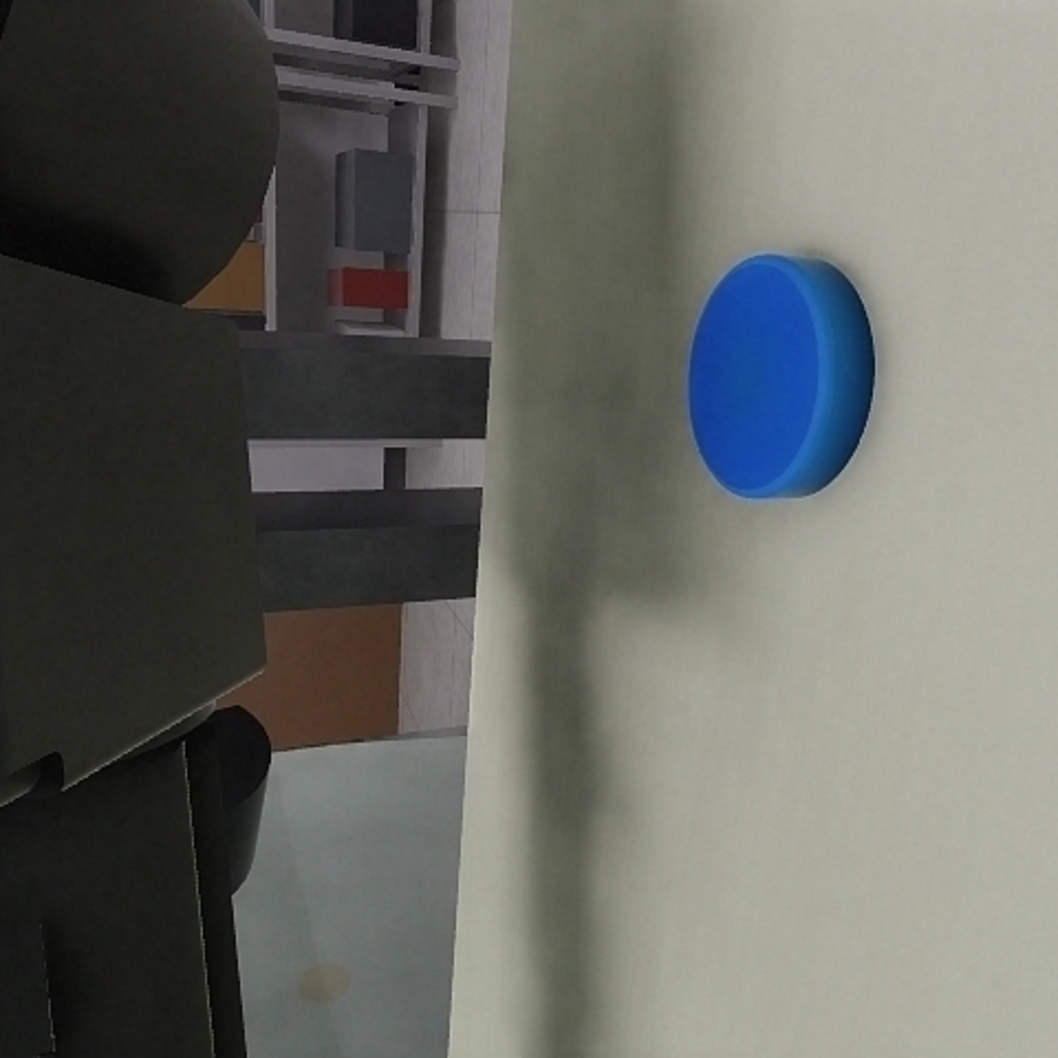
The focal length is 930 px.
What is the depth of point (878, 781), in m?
0.13
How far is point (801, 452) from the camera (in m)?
0.13
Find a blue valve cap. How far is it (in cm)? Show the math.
Position in the image: (812, 325)
Edge pixels: (781, 254), (781, 497)
Size in pixels = 497 - 254 = 243 px
Physical size ~ 3.5 cm
Distance = focal length * physical size / size in pixels = 930 * 3.5 / 243 = 13.4 cm
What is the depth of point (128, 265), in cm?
18.1
